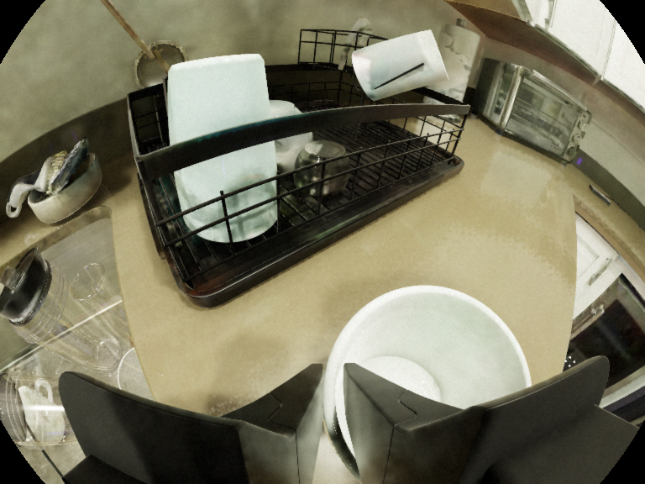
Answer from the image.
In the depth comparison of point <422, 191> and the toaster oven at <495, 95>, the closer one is point <422, 191>.
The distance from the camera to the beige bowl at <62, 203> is 8 in.
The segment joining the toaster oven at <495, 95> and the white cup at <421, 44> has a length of 30 in.
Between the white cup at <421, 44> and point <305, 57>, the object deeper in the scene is point <305, 57>.
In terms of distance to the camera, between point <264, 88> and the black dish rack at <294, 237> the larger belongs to the black dish rack at <294, 237>.
